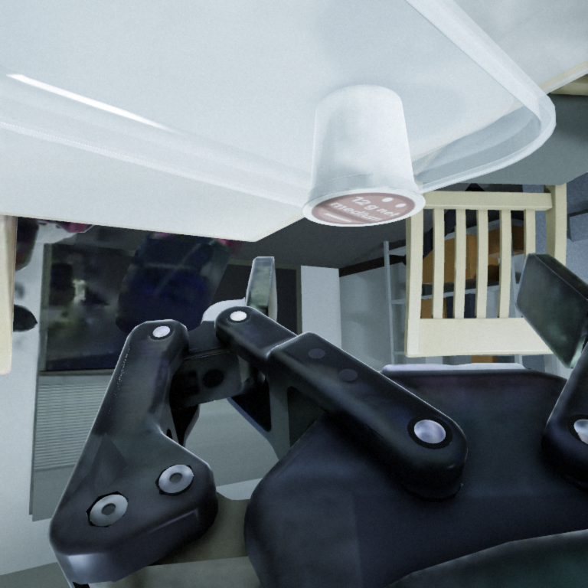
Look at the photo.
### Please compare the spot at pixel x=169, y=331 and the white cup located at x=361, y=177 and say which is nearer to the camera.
spot at pixel x=169, y=331

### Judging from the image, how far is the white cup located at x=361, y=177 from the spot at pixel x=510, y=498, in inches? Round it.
5

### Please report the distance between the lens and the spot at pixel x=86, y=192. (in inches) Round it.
11

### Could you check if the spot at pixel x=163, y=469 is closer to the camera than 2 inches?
No

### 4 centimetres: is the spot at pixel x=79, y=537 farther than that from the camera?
Yes

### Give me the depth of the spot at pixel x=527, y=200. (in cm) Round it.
112

